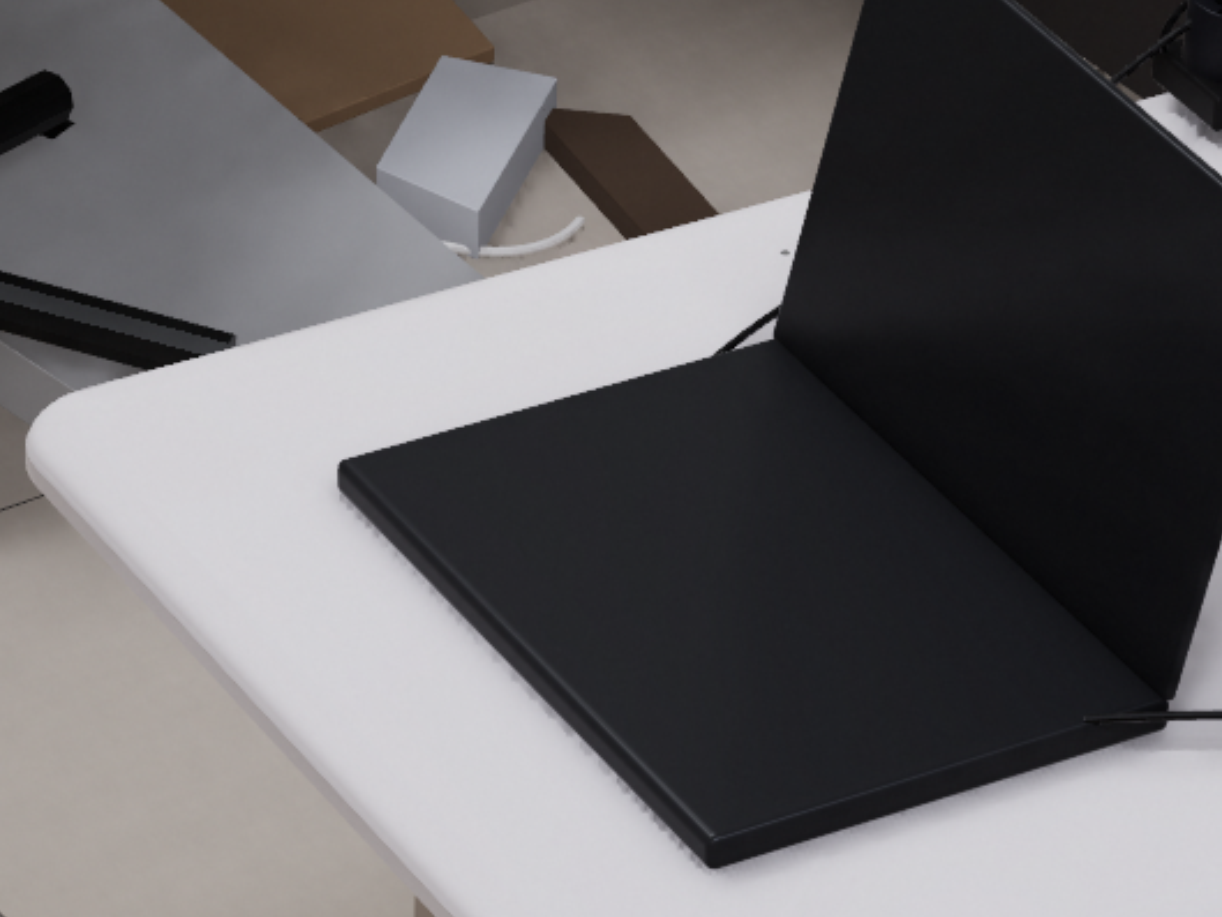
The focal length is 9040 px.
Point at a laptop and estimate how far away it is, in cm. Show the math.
Pixel: (853, 615)
Endpoints: (596, 753), (1191, 150)
Apparent size = √((1191 − 596)² + (753 − 150)²) = 847 px
True size ≈ 41.0 cm
Distance = focal length × true size ÷ apparent size = 9040 × 41.0 ÷ 847 = 437.6 cm
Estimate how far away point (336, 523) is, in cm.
453.6
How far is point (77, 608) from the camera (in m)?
5.838
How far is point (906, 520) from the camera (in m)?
4.526
